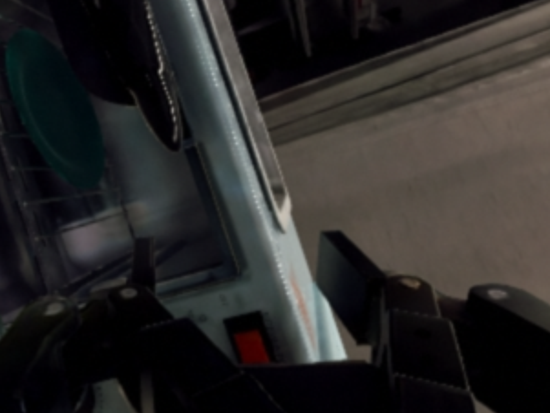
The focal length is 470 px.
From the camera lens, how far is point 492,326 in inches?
5.20

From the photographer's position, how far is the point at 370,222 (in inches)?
49.50

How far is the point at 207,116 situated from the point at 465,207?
3.710 ft

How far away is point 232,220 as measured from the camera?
186 millimetres

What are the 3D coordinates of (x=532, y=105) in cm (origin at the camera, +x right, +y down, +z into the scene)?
(54.5, -23.3, 131.1)

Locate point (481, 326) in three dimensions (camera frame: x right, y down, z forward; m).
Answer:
(0.045, 0.029, 0.131)

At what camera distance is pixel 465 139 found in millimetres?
1305

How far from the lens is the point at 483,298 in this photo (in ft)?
0.430

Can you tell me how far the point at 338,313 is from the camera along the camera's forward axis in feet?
0.527

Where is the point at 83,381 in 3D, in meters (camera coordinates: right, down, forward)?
(-0.049, 0.044, 0.109)

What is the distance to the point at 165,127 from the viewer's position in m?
0.165

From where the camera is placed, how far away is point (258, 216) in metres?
0.186

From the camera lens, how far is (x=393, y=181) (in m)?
1.291
